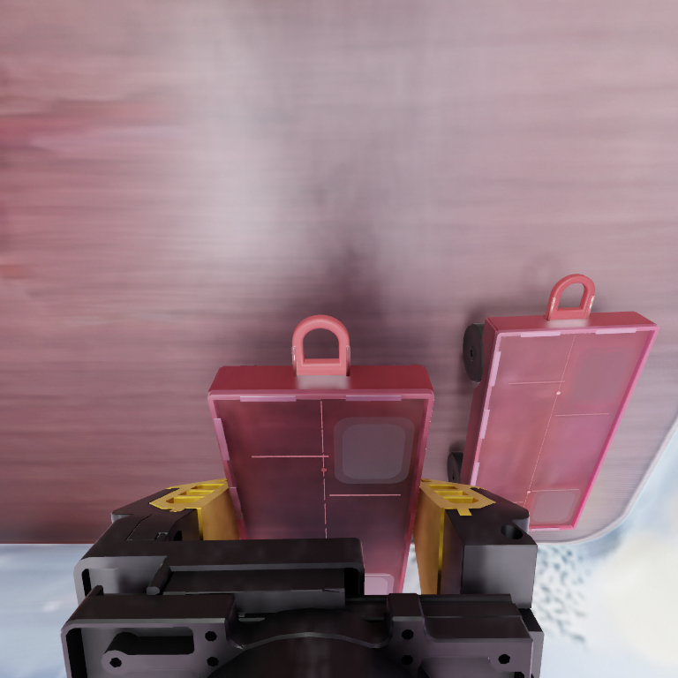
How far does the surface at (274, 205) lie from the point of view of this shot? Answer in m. 0.185m
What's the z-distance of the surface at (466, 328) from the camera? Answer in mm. 214mm
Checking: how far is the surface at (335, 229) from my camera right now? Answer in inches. 7.5in
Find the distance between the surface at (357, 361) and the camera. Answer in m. 0.230m
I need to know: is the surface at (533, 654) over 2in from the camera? Yes
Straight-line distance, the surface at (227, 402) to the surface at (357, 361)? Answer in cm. 11.8cm
